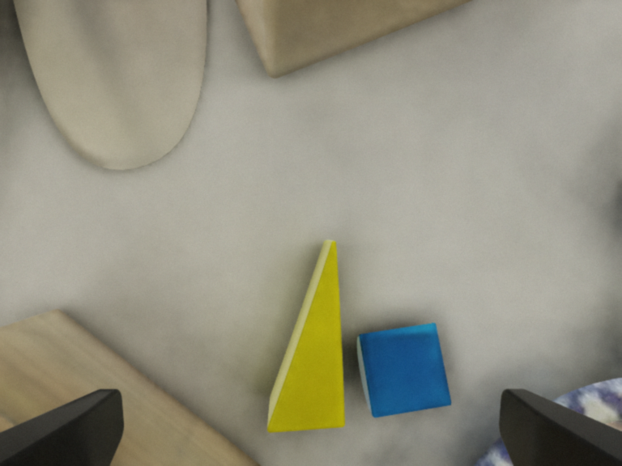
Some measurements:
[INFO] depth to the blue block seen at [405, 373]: 15.1 centimetres
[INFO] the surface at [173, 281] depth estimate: 16.1 centimetres
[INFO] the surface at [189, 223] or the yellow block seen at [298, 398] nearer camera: the yellow block seen at [298, 398]
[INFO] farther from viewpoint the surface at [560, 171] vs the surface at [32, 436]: the surface at [560, 171]
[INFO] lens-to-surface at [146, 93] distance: 15.7 centimetres
